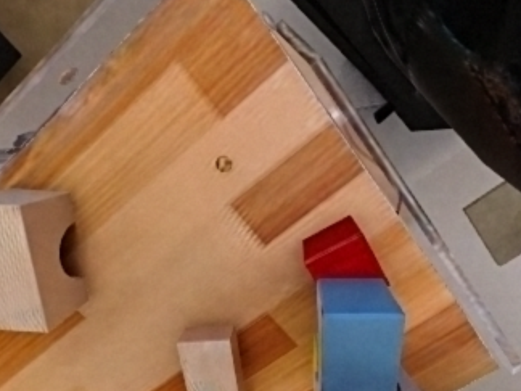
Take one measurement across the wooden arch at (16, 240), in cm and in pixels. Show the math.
Real span ~ 6.6 cm
Opposite edges: (7, 190), (34, 331)
Apparent span = sqrt((34 - 7)**2 + (331 - 190)**2) = 144 px
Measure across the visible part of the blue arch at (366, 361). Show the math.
Real span ~ 3.0 cm
Opposite edges: (318, 360), (400, 362)
Apparent span = sqrt((400 - 318)**2 + (362 - 360)**2) = 82 px
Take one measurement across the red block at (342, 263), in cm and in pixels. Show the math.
Real span ~ 2.8 cm
Opposite edges: (313, 279), (371, 249)
Apparent span = sqrt((371 - 313)**2 + (279 - 249)**2) = 65 px
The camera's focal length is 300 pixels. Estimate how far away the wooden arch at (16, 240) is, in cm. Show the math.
Depth = focal length * real span / apparent span = 300 * 6.6 / 144 = 13.8 cm
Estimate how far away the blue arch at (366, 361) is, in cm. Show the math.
Depth = focal length * real span / apparent span = 300 * 3.0 / 82 = 11.0 cm
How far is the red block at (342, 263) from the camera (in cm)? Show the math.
Depth = focal length * real span / apparent span = 300 * 2.8 / 65 = 12.9 cm
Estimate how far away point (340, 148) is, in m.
0.143
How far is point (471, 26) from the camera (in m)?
0.228
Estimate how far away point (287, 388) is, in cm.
18.7
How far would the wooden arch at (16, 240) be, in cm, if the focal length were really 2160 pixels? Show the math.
Depth = focal length * real span / apparent span = 2160 * 6.6 / 144 = 99.0 cm
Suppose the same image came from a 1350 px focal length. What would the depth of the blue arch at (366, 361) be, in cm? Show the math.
Depth = focal length * real span / apparent span = 1350 * 3.0 / 82 = 49.4 cm
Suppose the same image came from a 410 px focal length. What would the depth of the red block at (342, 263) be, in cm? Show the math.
Depth = focal length * real span / apparent span = 410 * 2.8 / 65 = 17.7 cm
